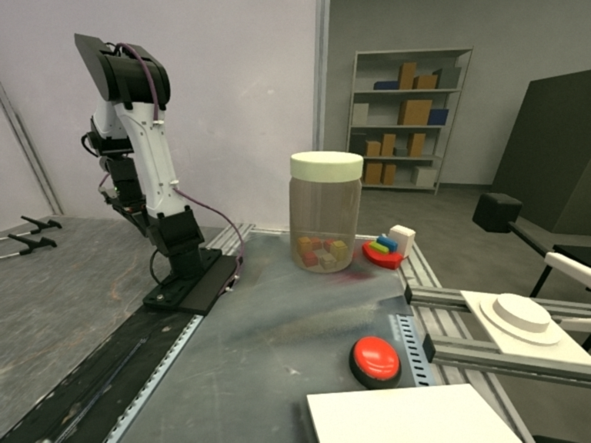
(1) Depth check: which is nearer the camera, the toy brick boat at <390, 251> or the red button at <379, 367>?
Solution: The red button is the nearer one.
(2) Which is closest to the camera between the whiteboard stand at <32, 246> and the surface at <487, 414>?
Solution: The closer one is the surface at <487, 414>.
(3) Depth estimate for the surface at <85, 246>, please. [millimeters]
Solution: Around 656 millimeters.
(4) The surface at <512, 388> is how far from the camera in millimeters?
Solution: I'd estimate 1009 millimeters.
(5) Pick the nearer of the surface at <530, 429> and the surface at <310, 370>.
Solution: The surface at <310, 370>, by the look of it.
